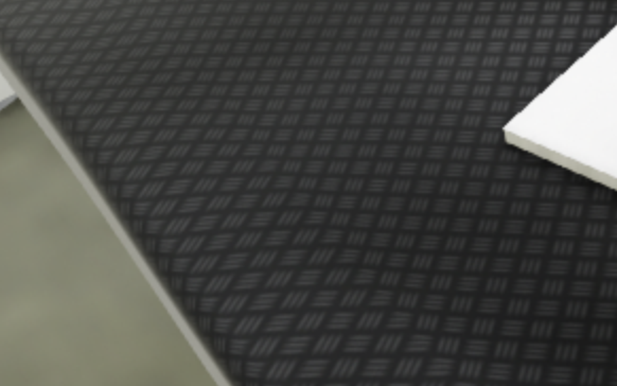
**How far away does the point at column 255, row 68 sit from the point where this was shot?**
58.2 cm.

**Give me the range from the camera to the point at column 429, row 177.**
51.1 cm.

**distance camera the point at column 416, row 51**
56.4 cm.

**what depth is the point at column 586, row 302 at**
45.2 cm.

**For the point at column 151, row 15 and the point at column 346, row 162, which is farther from the camera?**
The point at column 151, row 15.

